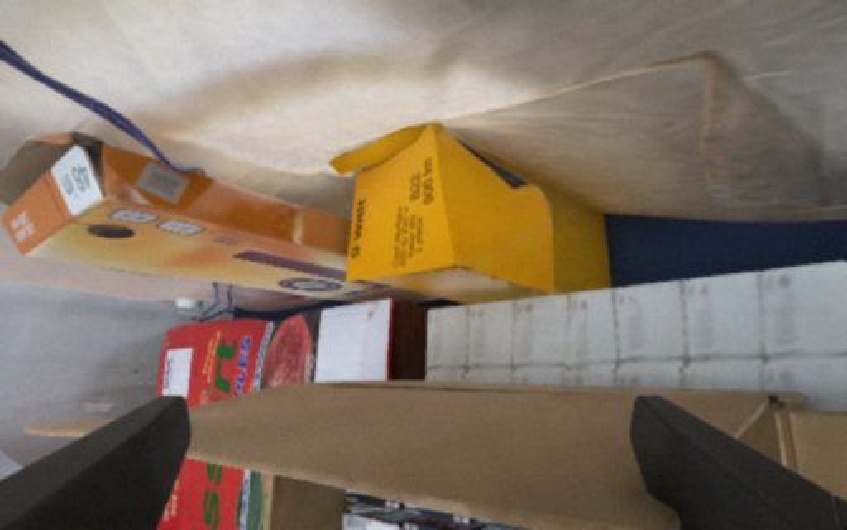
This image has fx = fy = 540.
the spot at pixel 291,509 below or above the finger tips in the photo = below
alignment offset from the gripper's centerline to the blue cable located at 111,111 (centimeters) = left: 12.4, up: 4.8
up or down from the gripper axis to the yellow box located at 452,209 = down
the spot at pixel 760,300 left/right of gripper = right
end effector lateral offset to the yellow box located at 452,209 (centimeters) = right: 2.0
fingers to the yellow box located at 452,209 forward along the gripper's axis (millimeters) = 229
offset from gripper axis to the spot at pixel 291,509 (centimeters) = left: 7.9, down: 19.4
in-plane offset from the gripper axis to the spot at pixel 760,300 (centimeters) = right: 19.9, down: 6.3
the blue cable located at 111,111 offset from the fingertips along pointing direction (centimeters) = 13.8
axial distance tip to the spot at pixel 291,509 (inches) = 6.8
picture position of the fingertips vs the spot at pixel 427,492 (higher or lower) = higher
